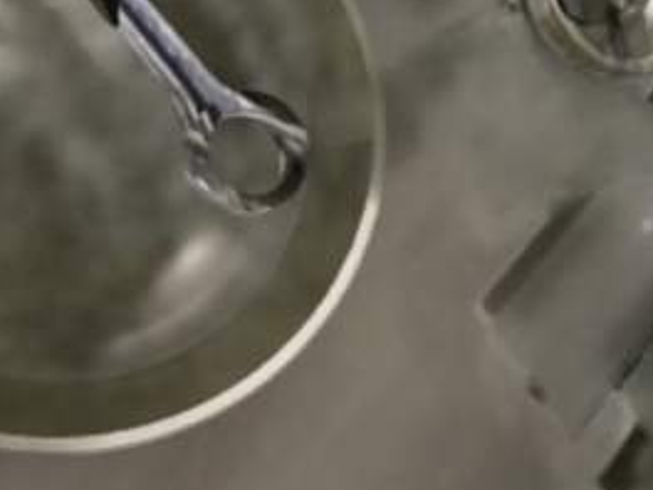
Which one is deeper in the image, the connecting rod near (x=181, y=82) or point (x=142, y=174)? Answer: Point (x=142, y=174).
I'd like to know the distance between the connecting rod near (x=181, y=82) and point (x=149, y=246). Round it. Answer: 7 cm.
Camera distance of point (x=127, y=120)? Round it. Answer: 31 cm.
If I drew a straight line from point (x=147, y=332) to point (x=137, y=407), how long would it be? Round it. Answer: 4 cm.
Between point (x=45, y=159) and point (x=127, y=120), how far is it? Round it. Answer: 4 cm.
